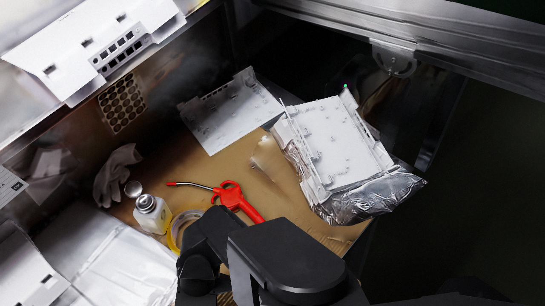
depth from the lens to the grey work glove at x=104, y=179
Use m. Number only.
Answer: 0.997
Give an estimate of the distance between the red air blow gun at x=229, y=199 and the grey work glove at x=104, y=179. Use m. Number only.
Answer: 0.288
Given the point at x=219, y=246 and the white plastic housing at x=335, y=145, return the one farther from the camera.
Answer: white plastic housing at x=335, y=145
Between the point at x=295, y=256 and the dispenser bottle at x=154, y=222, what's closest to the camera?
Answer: point at x=295, y=256
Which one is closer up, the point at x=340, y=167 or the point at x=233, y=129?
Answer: point at x=340, y=167
